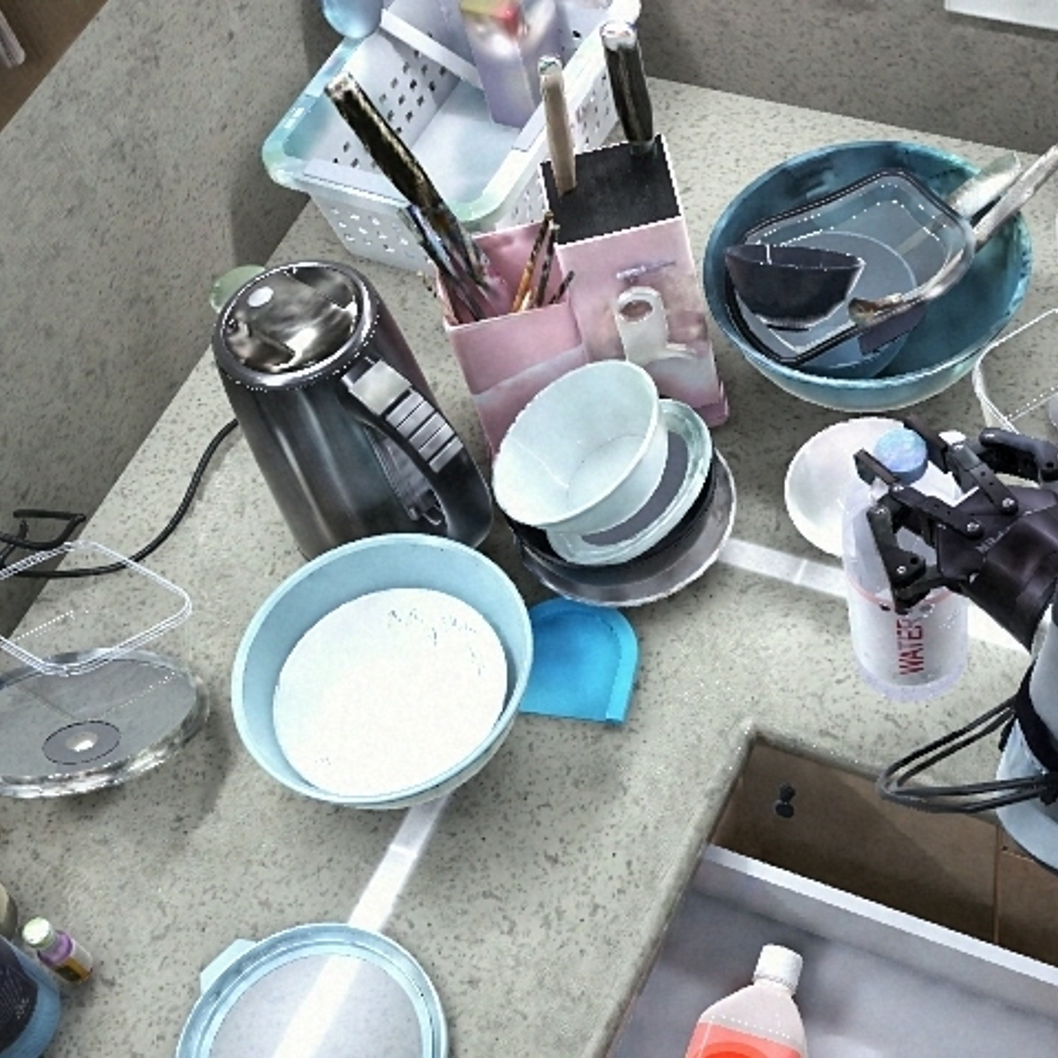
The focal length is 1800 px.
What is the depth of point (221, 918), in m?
1.299
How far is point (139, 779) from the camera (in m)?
1.370
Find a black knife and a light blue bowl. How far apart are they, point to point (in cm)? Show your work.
Black knife: pixel (411, 184), depth ≈ 136.4 cm
Light blue bowl: pixel (292, 600), depth ≈ 134.0 cm
Offset in the image plane ≈ 32.6 cm
Depth offset = 136.4 - 134.0 = 2.4 cm
Distance = √(offset in the image plane² + depth offset²) = √(32.6² + 2.4²) = 32.7 cm
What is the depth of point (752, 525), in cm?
142.9
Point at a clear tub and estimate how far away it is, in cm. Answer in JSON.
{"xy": [95, 605], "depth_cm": 146.0}
